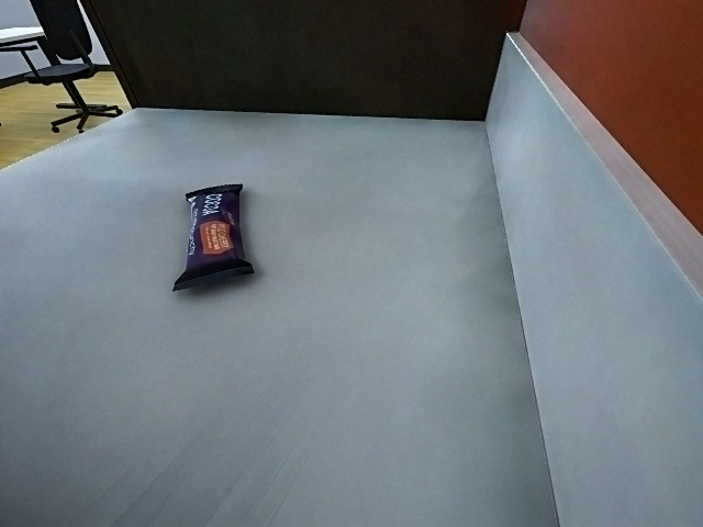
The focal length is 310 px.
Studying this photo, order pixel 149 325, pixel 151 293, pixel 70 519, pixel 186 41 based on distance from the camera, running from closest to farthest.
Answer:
pixel 70 519, pixel 149 325, pixel 151 293, pixel 186 41

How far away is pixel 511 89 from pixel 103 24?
1.980ft

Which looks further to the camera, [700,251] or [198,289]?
[198,289]

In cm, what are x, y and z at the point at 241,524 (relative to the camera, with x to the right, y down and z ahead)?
(-4.7, 11.0, 13.1)

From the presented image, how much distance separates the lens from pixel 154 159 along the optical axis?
0.401m

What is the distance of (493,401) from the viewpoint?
0.164 meters

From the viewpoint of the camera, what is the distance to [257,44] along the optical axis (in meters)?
0.451

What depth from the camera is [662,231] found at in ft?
0.323

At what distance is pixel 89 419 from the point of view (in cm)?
16.5

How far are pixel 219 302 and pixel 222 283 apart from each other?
18mm

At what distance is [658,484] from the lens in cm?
8.4

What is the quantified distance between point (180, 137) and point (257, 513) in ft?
1.568

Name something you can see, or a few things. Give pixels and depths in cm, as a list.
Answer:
- purple snack bar [216, 212]: 27.4 cm

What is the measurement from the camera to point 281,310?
214mm

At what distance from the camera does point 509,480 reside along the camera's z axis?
0.139 m

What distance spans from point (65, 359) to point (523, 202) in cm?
32.2

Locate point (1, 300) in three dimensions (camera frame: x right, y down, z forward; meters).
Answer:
(-0.260, 0.027, 0.231)

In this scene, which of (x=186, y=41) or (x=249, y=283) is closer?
(x=249, y=283)
